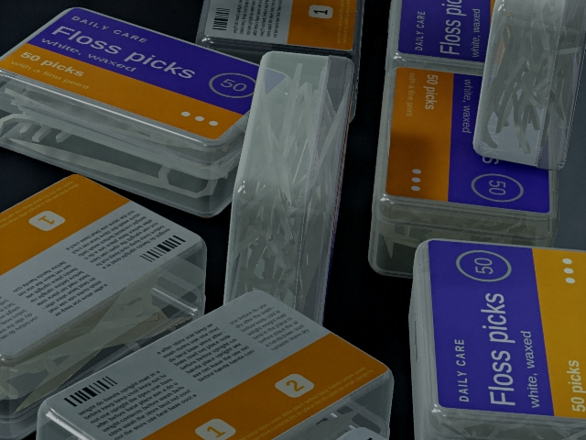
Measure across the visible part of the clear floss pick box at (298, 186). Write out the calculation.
Physical span ≈ 3.1 cm
Edge pixels: (235, 178), (341, 192)
Span in the image = √((341 − 235)² + (192 − 178)²) = 107 px
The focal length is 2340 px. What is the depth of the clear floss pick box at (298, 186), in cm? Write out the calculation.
Depth = focal length × physical span ÷ span in the image = 2340 × 3.1 ÷ 107 = 67.8 cm
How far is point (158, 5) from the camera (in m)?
0.861
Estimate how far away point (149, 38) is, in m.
0.778
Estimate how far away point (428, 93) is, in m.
0.763
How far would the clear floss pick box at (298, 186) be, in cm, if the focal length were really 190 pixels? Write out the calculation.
Depth = focal length × physical span ÷ span in the image = 190 × 3.1 ÷ 107 = 5.5 cm
